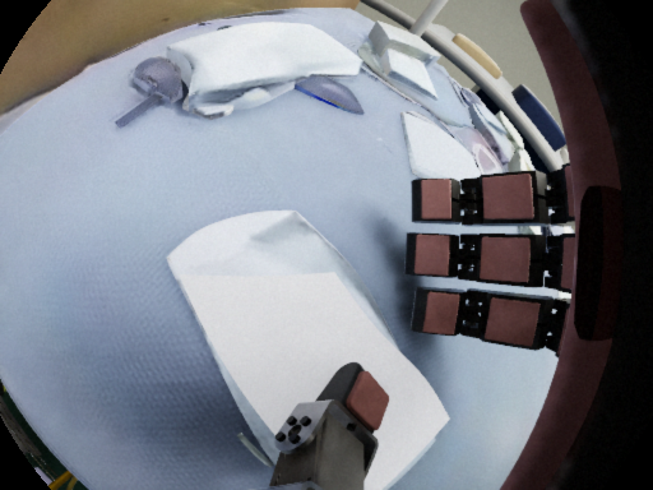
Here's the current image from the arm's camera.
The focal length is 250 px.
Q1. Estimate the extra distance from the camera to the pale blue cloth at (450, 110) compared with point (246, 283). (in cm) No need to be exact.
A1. Close to 19 cm.

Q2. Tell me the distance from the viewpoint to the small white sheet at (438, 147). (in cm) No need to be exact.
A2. That's 23 cm.

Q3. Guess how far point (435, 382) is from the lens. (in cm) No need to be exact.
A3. I'd say 14 cm.

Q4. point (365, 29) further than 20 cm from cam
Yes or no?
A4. yes

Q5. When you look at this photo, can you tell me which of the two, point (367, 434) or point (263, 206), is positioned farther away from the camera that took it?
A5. I'd go with point (263, 206).

